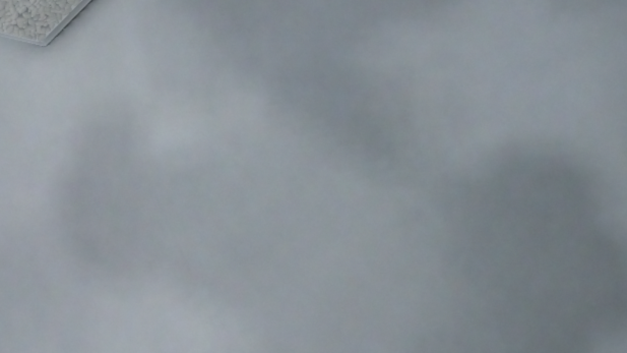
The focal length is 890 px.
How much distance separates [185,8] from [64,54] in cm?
6.0

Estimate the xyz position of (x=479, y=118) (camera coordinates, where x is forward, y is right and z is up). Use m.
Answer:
(0.269, 0.049, 0.017)

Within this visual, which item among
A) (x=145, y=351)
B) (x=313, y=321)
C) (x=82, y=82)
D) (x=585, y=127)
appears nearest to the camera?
(x=585, y=127)

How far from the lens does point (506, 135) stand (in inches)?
10.40

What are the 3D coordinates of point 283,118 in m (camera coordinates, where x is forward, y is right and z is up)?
(0.300, -0.010, 0.020)

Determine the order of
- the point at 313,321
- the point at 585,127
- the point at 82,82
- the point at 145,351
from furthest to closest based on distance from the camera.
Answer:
1. the point at 82,82
2. the point at 145,351
3. the point at 313,321
4. the point at 585,127

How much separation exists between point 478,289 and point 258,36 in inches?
4.53

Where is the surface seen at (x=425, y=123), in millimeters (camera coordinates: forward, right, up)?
(276, 34, 16)

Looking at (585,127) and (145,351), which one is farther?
(145,351)

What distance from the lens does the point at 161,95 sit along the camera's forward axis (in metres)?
0.33

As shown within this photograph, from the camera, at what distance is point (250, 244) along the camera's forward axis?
0.983 ft

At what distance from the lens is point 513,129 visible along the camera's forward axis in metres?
0.26

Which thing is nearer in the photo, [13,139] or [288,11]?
[288,11]

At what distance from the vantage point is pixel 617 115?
251 millimetres

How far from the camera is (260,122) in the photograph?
0.996 feet

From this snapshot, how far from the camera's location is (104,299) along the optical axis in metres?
0.33

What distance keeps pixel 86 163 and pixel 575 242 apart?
18.3cm

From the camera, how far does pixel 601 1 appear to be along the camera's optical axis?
25.7 cm

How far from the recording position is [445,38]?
0.28 m

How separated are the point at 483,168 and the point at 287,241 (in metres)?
0.07

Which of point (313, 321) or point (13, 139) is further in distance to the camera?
point (13, 139)

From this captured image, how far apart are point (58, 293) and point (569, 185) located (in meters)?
0.19

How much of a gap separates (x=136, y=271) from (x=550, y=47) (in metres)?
0.16
